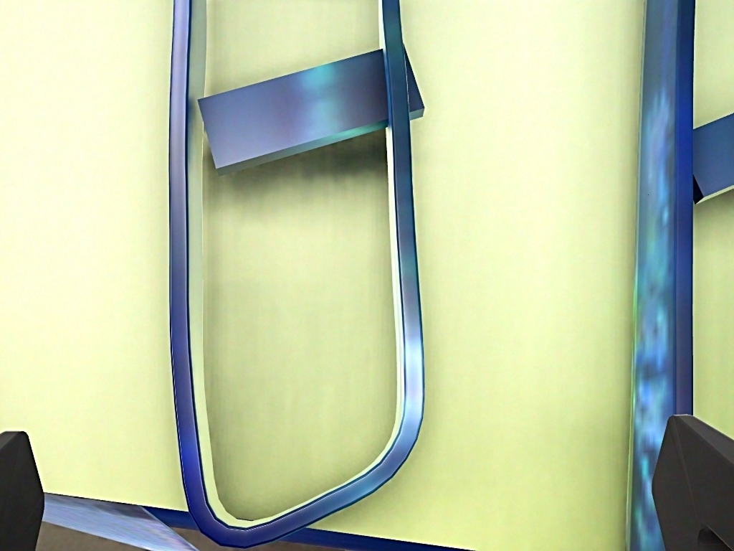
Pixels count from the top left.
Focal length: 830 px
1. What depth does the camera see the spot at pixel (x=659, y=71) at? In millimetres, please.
201 millimetres
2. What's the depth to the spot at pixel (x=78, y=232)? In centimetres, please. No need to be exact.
21 centimetres
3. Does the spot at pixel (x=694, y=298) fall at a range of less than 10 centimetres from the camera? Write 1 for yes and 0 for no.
0
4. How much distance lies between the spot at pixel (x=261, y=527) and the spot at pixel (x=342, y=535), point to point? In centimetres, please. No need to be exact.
26 centimetres
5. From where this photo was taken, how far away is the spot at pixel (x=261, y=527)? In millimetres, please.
161 millimetres
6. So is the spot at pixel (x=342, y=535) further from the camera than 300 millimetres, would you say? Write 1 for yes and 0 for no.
1
